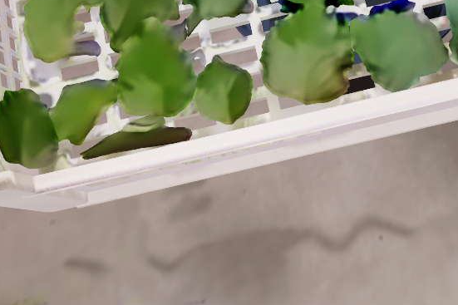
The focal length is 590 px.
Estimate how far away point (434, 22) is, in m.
0.47
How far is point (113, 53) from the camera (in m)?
0.49
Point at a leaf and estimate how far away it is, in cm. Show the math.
Position in the image: (383, 42)
Edges: (363, 63), (432, 22)
Size in pixels = √((432 - 363)² + (63 - 22)²) = 80 px
Real size ≈ 6.3 cm
Distance from the camera = focal length × real size / size in pixels = 590 × 6.3 / 80 = 46.5 cm
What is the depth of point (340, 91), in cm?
44.3
